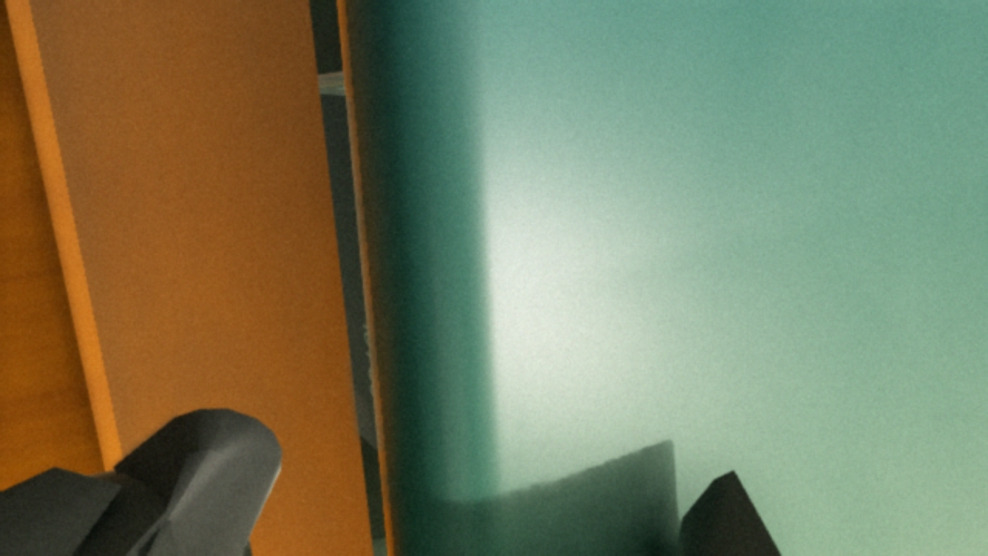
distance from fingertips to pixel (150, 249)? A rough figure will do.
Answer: roughly 13 cm
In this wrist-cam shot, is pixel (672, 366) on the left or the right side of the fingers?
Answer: Hmm, right.
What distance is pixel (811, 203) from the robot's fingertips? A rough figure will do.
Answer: Distance is 5 cm.
